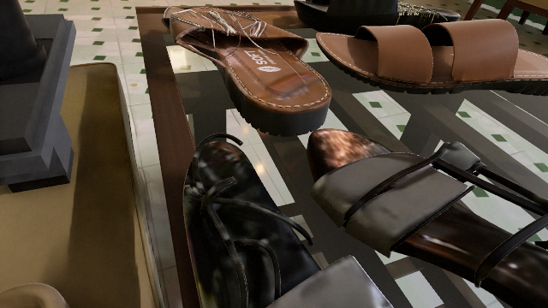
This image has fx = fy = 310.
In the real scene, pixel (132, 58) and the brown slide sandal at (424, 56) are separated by 1213 millimetres, point to point.
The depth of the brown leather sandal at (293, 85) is 247 millimetres.
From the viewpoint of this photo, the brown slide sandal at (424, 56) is 289 millimetres away.
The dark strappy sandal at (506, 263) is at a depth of 127 millimetres.
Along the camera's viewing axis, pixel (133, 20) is 1536 millimetres out.
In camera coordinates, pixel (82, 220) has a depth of 274 millimetres.
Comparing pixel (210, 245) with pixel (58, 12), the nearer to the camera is pixel (210, 245).
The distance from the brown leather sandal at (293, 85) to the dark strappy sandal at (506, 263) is 176 millimetres.
